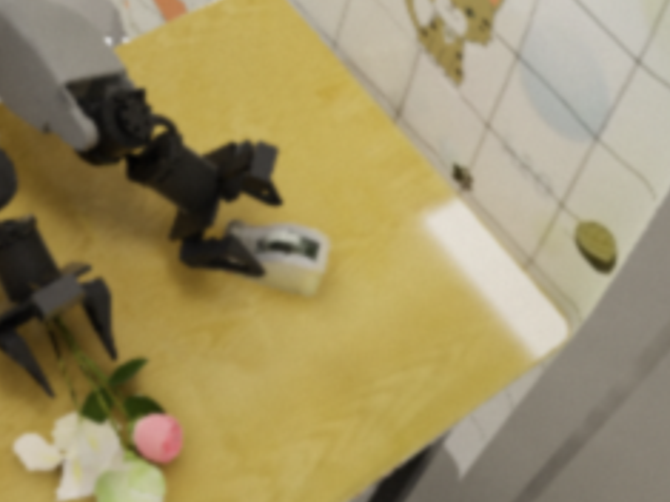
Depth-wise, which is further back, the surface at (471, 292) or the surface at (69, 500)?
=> the surface at (471, 292)
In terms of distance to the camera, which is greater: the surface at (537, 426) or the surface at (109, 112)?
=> the surface at (537, 426)
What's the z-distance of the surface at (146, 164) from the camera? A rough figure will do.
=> 135cm
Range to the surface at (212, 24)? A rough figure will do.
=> 162cm
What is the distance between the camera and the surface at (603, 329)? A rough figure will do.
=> 239cm
